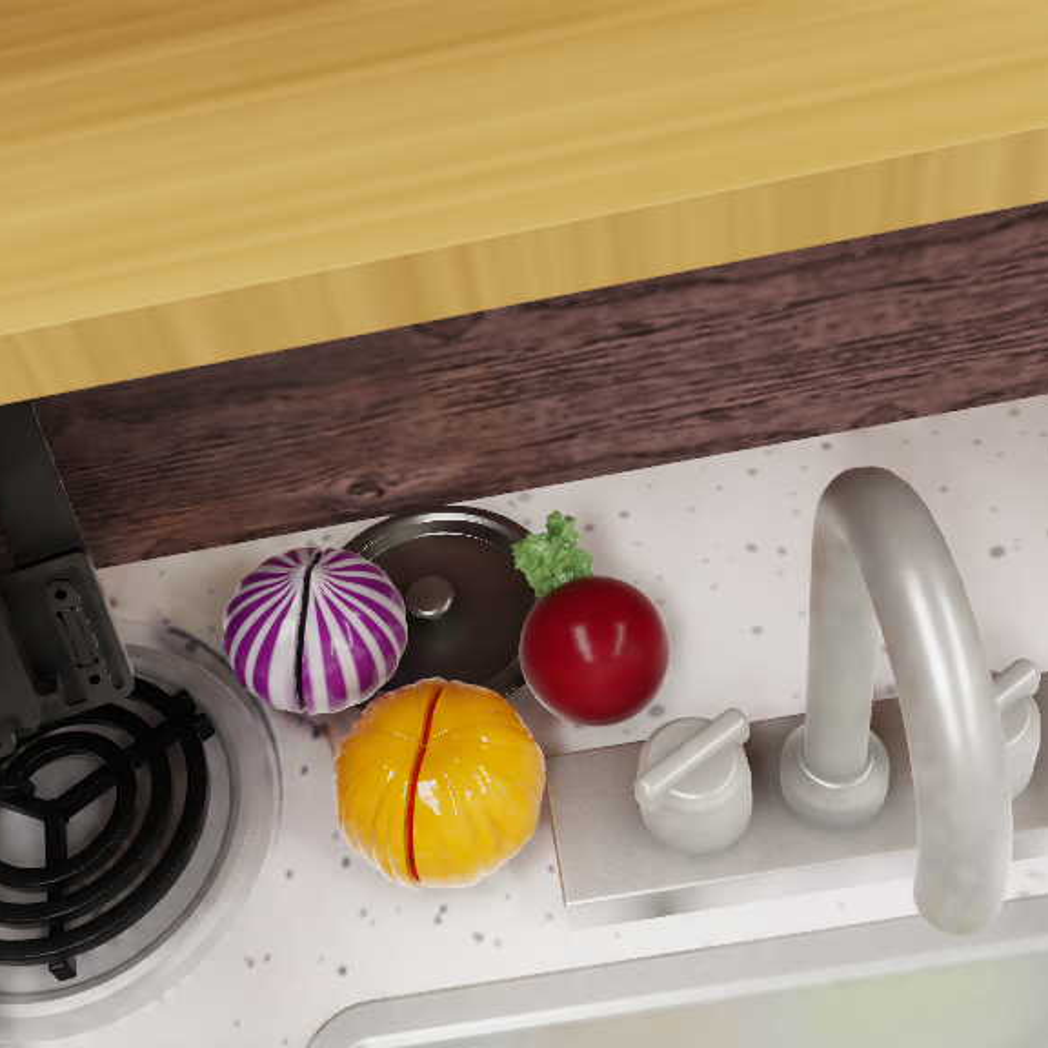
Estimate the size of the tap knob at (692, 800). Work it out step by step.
True size ≈ 3.9 cm
Edges: (690, 716), (694, 853)
Apparent size = sqrt((694 - 690)^2 + (853 - 716)^2) = 137 px
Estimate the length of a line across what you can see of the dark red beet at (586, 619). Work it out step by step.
True size ≈ 4.4 cm
Edges: (524, 677), (627, 582)
Apparent size = sqrt((627 - 524)^2 + (677 - 582)^2) = 140 px
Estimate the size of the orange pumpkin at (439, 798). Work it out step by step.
True size ≈ 6.2 cm
Edges: (439, 676), (439, 887)
Apparent size = 887 - 676 = 211 px
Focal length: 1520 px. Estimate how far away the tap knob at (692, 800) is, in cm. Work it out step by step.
Distance from the camera = focal length * true size / apparent size = 1520 * 3.9 / 137 = 43.3 cm
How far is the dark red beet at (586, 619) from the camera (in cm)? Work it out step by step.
Distance from the camera = focal length * true size / apparent size = 1520 * 4.4 / 140 = 47.8 cm
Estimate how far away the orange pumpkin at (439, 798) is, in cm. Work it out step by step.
Distance from the camera = focal length * true size / apparent size = 1520 * 6.2 / 211 = 44.7 cm
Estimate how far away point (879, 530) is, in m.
0.295
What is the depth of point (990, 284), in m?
0.491
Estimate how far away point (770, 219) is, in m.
0.215
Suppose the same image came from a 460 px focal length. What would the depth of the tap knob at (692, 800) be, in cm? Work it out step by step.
Distance from the camera = focal length * true size / apparent size = 460 * 3.9 / 137 = 13.1 cm
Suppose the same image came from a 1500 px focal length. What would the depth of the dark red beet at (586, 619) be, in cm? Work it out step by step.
Distance from the camera = focal length * true size / apparent size = 1500 * 4.4 / 140 = 47.1 cm
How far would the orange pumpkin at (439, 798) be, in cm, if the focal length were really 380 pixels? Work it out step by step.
Distance from the camera = focal length * true size / apparent size = 380 * 6.2 / 211 = 11.2 cm
